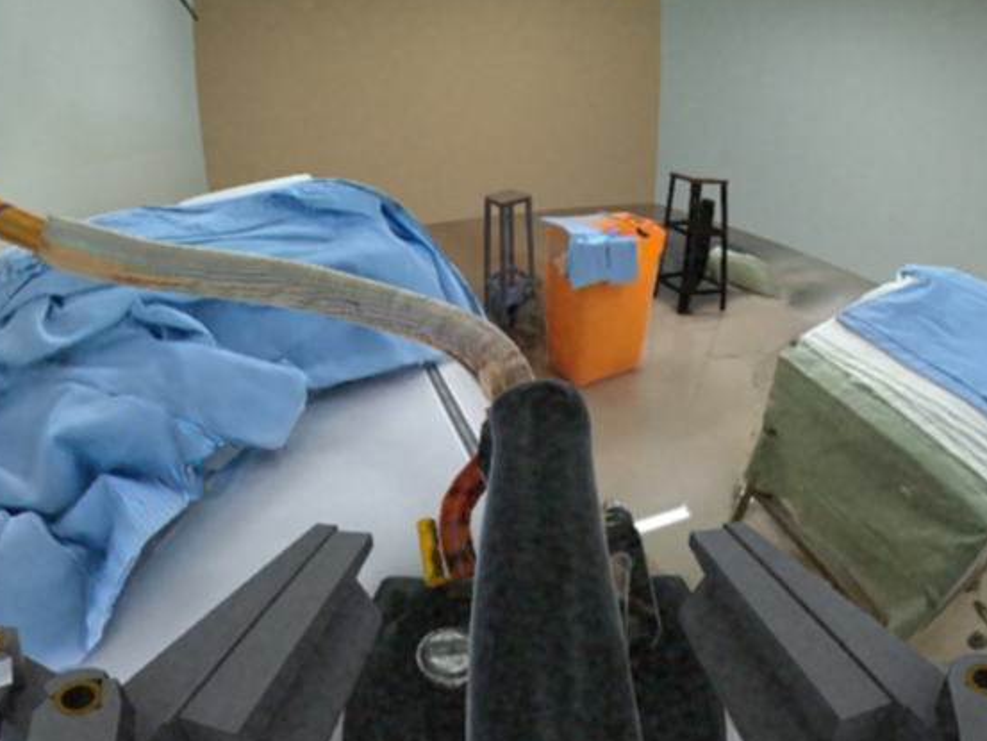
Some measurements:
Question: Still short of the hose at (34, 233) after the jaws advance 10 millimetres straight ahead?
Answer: Yes

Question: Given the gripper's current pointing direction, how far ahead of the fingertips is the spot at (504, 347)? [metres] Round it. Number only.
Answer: 0.10

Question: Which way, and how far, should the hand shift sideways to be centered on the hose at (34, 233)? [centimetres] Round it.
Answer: 18 left

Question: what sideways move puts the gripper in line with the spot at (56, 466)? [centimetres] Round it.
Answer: 25 left

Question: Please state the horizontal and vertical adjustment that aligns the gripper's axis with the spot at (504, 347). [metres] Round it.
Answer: 0.01 left and 0.04 up

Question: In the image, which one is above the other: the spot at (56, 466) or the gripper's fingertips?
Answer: The spot at (56, 466)

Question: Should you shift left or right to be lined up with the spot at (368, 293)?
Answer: left

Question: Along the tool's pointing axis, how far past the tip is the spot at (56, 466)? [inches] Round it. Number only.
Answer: 3

